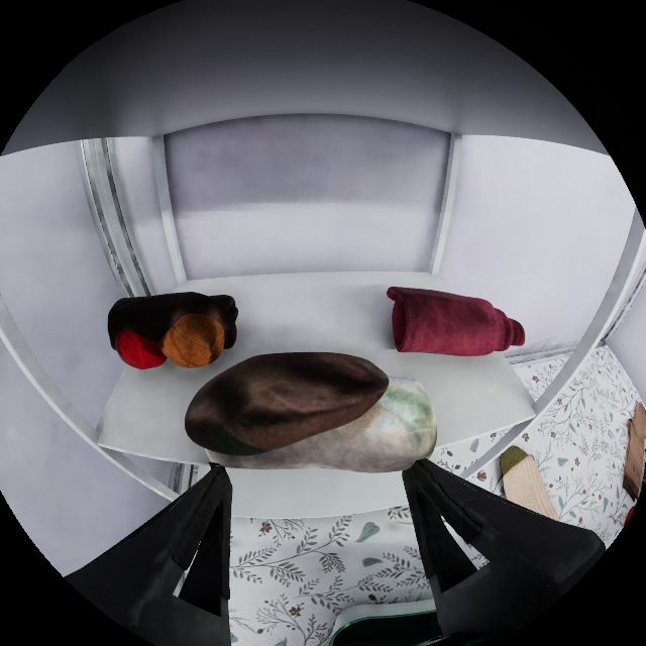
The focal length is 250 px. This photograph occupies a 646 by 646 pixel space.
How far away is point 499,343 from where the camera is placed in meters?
0.138

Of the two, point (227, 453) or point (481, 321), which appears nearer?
point (227, 453)

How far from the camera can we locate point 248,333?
0.177m

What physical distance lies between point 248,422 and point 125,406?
11.8 centimetres

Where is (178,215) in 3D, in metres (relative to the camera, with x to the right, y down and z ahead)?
(-0.150, -0.111, 0.212)

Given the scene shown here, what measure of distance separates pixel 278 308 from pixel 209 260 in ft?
0.385

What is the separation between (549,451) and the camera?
0.254 meters

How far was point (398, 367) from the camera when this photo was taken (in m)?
0.152

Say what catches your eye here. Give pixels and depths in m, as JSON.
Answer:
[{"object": "dark red rolled sock", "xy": [463, 327], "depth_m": 0.135}]

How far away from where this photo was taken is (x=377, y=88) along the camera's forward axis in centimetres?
8.8

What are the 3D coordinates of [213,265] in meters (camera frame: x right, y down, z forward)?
(-0.123, -0.064, 0.258)

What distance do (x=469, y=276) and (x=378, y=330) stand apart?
0.208 m

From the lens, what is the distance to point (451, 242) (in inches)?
10.31

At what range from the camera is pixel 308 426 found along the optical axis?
68 mm

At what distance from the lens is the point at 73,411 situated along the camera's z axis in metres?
0.080

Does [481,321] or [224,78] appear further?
[481,321]

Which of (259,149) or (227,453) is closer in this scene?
(227,453)

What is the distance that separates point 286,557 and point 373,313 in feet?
0.922
